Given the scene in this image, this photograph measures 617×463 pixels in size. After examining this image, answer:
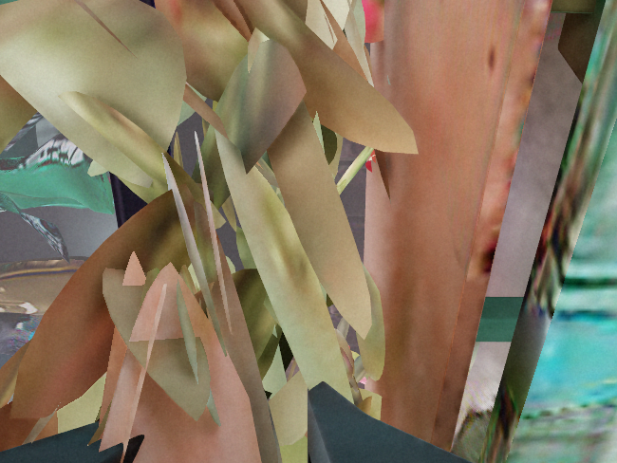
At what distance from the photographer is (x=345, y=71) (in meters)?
0.127

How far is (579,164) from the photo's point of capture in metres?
0.115

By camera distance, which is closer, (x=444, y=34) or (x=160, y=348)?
(x=160, y=348)

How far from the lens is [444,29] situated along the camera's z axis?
14.9cm

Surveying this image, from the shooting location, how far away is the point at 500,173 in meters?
0.112

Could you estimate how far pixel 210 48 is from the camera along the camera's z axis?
0.165 meters

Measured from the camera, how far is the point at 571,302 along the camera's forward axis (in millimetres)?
125

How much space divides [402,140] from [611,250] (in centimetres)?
4.6

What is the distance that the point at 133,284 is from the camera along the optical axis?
92 millimetres

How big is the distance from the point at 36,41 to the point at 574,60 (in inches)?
4.92

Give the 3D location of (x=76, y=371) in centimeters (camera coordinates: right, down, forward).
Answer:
(-3.0, 1.8, 7.5)

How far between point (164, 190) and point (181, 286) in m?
0.050

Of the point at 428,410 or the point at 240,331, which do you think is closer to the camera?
the point at 240,331

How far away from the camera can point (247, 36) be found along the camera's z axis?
0.507 ft

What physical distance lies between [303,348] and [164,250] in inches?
1.25

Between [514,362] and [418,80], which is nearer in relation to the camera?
[514,362]

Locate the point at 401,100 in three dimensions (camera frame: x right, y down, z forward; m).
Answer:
(0.034, -0.047, 0.215)
